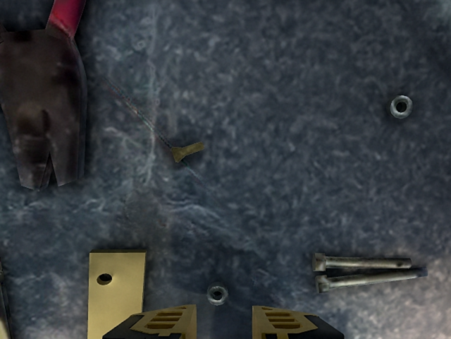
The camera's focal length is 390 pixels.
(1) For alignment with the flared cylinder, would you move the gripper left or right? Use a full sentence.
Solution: The flared cylinder is positioned to the gripper's left.
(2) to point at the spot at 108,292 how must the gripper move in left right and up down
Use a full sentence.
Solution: The alignment correction needed for the spot at 108,292 in the gripper's own frame is 2.3 inches left and 0.3 inches up.
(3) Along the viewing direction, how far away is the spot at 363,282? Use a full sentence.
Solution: The camera sees the spot at 363,282 at a depth of 7.9 inches.
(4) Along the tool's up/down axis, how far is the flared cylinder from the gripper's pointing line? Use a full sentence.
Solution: In the eye-in-hand camera, the up/down gap between the gripper's aim and the flared cylinder is 3.3 inches up.
